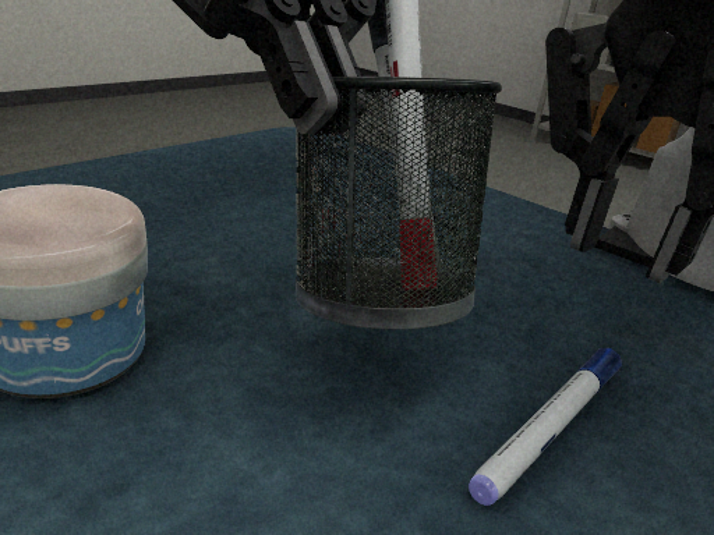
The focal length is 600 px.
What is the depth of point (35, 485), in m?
0.243
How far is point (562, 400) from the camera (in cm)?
30.6
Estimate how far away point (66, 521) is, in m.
0.230
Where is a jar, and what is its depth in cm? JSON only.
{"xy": [32, 367], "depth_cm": 27.1}
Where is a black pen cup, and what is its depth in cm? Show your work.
Location: (347, 303)
Opposite edges: (386, 329), (400, 76)
Size in the image = √((400 − 386)² + (329 − 76)²) = 253 px
Real size ≈ 9.8 cm
Distance from the camera = focal length × real size / size in the image = 600 × 9.8 / 253 = 23.2 cm
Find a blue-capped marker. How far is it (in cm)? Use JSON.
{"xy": [508, 466], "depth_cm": 26.3}
